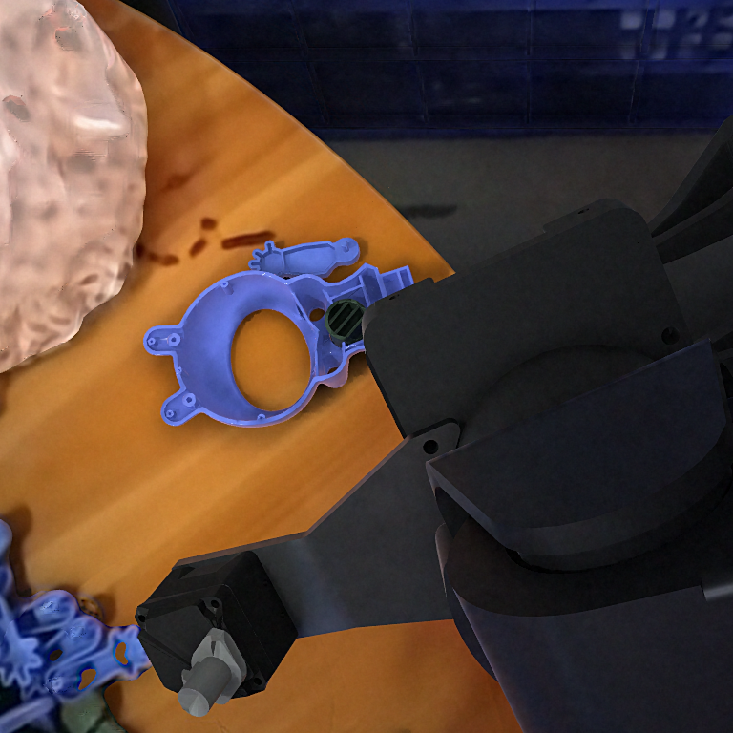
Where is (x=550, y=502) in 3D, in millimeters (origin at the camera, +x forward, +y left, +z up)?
(182, -27, -20)

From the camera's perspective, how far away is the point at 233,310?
19.59 inches

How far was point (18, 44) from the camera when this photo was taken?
499mm

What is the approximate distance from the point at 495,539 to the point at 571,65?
1060mm

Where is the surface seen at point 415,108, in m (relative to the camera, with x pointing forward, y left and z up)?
(1.291, -0.051, 0.268)

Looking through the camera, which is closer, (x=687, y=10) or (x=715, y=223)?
(x=715, y=223)

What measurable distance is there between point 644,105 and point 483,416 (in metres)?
1.06

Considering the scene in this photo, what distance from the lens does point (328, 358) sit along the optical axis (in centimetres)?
48.8

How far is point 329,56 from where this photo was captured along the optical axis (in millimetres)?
1185

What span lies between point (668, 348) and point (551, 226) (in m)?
0.04

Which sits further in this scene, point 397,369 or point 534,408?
point 397,369

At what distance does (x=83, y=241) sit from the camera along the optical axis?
0.48m

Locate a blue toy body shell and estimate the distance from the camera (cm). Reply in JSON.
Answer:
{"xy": [208, 344], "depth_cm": 49.6}

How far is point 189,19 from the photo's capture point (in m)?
1.15

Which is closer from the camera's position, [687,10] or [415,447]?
[415,447]

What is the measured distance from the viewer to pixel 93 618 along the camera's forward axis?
473 mm

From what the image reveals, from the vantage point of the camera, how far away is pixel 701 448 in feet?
0.58

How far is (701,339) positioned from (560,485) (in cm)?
19.6
